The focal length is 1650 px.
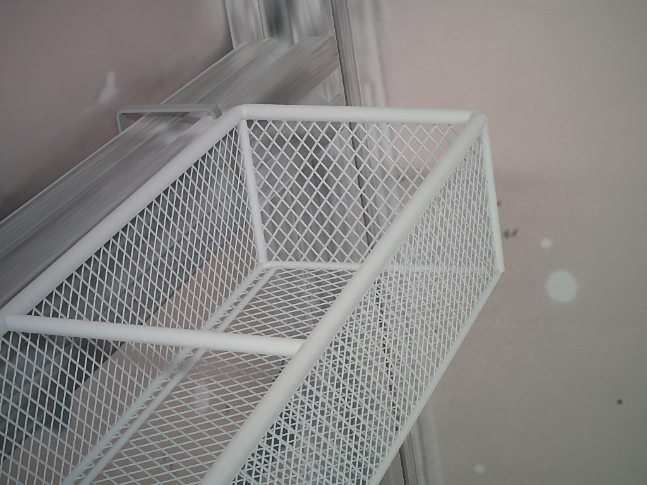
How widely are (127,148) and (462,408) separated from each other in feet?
0.755

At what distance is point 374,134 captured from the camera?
1.994 ft

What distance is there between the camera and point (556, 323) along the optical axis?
620 mm

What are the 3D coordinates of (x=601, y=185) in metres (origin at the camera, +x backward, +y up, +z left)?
(-0.590, 0.020, -0.100)

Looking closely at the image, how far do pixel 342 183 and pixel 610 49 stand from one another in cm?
10.3

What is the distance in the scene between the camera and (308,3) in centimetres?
55.2

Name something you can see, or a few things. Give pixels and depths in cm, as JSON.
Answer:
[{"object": "white wire basket", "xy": [31, 293], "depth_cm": 37.6}]

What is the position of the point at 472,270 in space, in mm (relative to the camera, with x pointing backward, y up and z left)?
(-482, -8, -44)

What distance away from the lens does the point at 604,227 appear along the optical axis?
0.597 metres

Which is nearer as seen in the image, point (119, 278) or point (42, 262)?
point (42, 262)

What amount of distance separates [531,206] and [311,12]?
0.373ft

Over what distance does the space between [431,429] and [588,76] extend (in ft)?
0.545

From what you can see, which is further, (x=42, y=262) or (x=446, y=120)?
(x=446, y=120)

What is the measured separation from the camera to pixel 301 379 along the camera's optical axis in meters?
0.331

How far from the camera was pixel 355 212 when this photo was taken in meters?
0.584

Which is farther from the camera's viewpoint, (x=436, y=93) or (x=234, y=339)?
(x=436, y=93)

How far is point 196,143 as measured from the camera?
45.5 centimetres

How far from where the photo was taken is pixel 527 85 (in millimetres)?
581
